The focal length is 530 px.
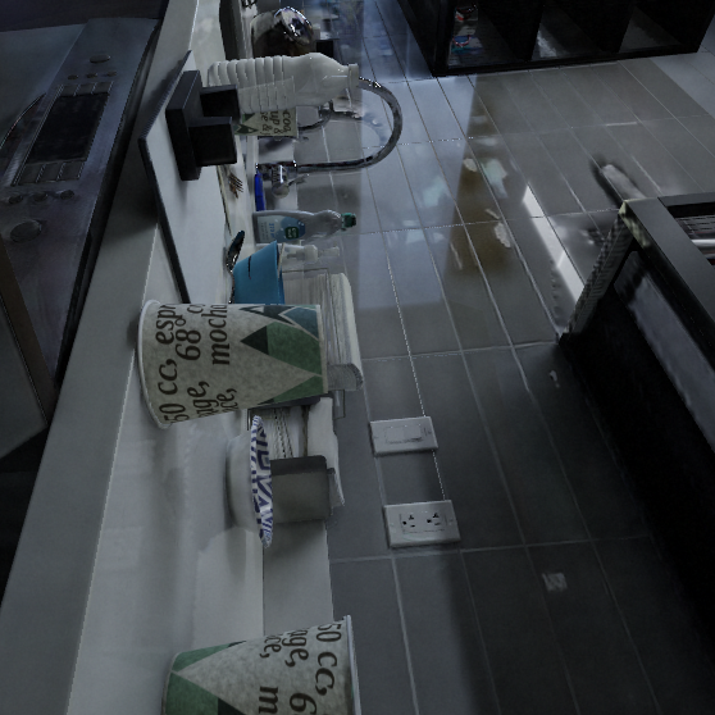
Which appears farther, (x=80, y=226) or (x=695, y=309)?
(x=695, y=309)

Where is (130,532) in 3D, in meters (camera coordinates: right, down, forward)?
(-0.123, 0.095, 0.274)

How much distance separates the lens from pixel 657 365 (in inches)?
33.69

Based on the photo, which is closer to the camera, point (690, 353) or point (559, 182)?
point (690, 353)

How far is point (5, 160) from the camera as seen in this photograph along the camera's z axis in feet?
1.463

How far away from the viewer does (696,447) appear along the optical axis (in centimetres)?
78.7

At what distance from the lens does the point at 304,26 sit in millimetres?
1680

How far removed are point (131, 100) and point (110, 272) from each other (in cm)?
24.8

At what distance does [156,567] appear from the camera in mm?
312

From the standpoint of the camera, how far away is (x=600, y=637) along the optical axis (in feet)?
2.537

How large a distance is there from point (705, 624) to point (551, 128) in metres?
1.373

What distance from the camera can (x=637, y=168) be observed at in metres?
1.517

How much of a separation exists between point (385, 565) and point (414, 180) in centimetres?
105.6

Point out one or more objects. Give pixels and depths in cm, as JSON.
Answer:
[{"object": "black holder", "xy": [199, 130], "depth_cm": 43.3}, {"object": "white board", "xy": [196, 218], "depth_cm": 50.3}, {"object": "plastic bottle", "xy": [251, 76], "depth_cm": 69.2}]

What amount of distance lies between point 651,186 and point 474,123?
53.1 cm

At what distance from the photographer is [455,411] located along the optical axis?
101.2 centimetres

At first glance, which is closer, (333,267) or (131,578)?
(131,578)

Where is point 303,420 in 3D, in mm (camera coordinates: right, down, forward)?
(-86, 98, 804)
